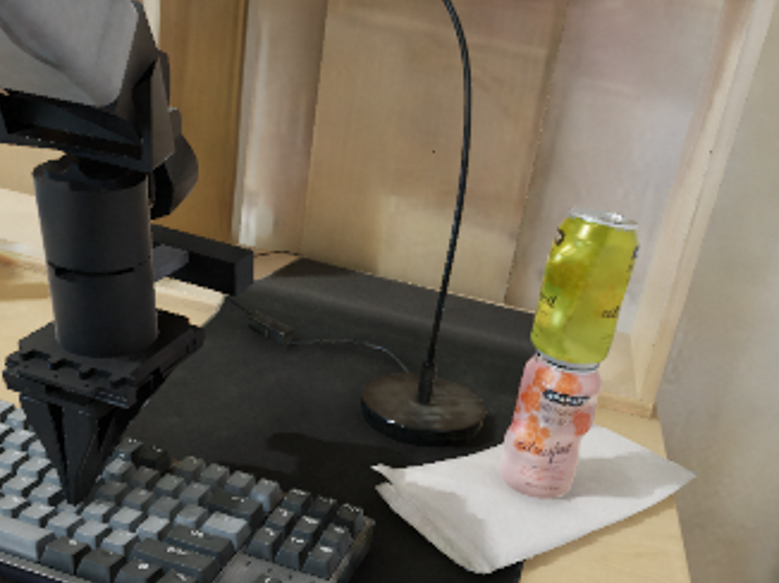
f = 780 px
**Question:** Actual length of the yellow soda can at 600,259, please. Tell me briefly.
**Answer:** Somewhere around 5.0 inches.

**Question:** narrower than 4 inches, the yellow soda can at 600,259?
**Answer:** yes

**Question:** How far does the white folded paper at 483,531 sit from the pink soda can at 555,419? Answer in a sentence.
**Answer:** That's roughly 4.2 inches.

